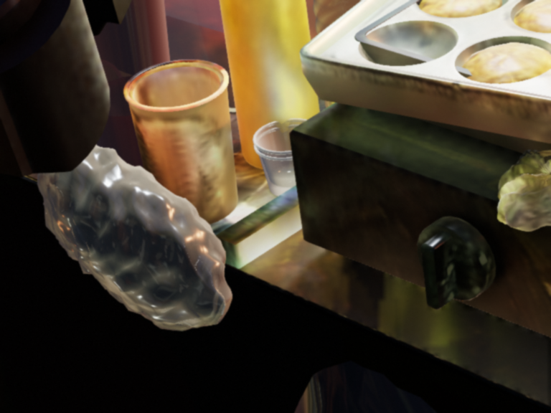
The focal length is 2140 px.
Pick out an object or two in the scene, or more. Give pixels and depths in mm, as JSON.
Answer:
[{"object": "orange cup", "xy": [175, 119], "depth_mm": 1438}]

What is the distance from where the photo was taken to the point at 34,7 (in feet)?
3.00

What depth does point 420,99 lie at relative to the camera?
131.6cm

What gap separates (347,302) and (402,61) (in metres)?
0.16

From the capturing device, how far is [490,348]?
1.32 meters

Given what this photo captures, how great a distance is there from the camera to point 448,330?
134.4 centimetres

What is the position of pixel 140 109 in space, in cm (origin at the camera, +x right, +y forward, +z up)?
(-9.1, 144.5, 6.6)

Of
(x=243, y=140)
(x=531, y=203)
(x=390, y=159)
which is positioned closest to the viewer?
(x=531, y=203)

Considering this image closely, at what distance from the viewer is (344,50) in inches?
54.05

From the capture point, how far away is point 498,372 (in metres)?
1.30

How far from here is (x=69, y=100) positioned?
94.6cm

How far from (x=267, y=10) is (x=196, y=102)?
3.53 inches

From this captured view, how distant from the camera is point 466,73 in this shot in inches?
52.15

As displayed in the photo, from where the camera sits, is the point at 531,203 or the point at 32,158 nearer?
the point at 32,158

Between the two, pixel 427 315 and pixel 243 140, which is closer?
pixel 427 315

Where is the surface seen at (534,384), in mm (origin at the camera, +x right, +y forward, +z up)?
(156, 1284, -107)

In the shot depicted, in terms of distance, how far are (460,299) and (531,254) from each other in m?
0.06

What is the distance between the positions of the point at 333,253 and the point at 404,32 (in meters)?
0.16
